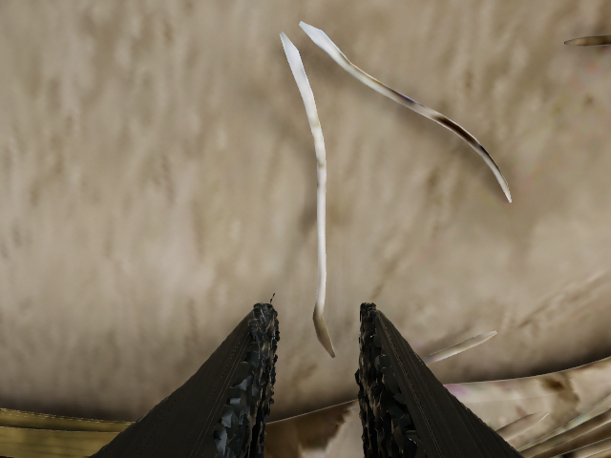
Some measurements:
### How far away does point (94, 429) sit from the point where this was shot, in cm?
11.8 cm

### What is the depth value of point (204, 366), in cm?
6.9 cm

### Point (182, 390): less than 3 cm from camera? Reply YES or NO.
NO

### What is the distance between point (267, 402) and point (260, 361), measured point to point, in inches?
0.6 in

